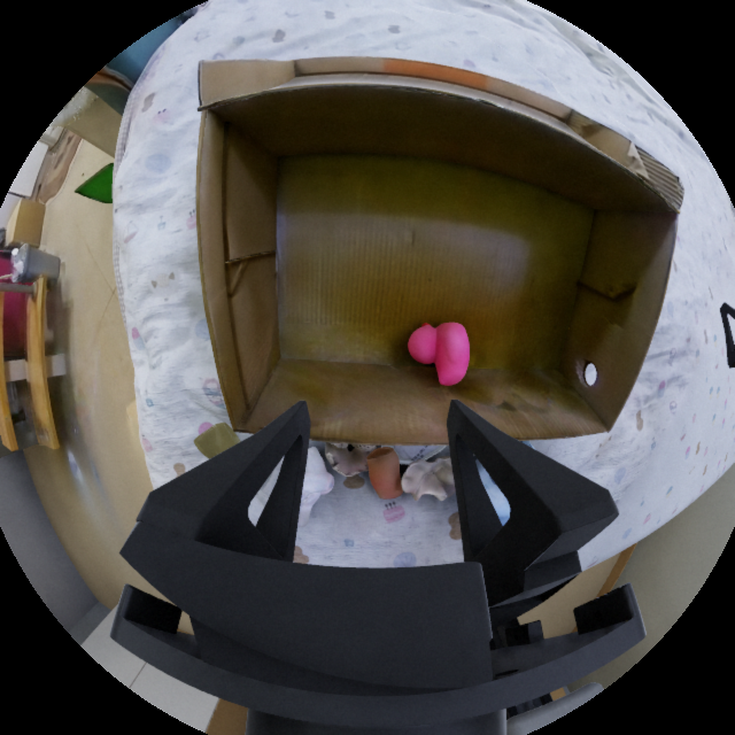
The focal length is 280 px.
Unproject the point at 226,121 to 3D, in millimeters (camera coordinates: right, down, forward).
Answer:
(-71, -124, 86)

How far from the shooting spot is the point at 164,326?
21.7 cm

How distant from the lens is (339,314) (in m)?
0.22

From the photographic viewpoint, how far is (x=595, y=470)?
0.777 feet

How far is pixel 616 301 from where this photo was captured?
0.504 feet

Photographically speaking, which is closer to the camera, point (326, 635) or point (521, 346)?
point (326, 635)

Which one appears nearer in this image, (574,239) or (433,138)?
(433,138)

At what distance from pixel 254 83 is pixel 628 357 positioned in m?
0.33

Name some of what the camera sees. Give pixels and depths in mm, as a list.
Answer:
- orange hollow cylinder [385,474]: 224 mm
- pink rubber duck [422,345]: 198 mm

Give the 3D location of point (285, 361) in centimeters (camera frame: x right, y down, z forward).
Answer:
(-7.0, -0.5, 22.8)

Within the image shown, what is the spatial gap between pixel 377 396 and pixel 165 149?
337 millimetres

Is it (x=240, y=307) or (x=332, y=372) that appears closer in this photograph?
(x=240, y=307)

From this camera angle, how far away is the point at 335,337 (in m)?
0.23

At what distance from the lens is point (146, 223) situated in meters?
0.19

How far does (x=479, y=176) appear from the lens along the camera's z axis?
0.16 m

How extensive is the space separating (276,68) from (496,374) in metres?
0.32

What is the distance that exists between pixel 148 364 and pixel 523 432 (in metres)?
0.35

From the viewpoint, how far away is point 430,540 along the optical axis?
0.779 ft
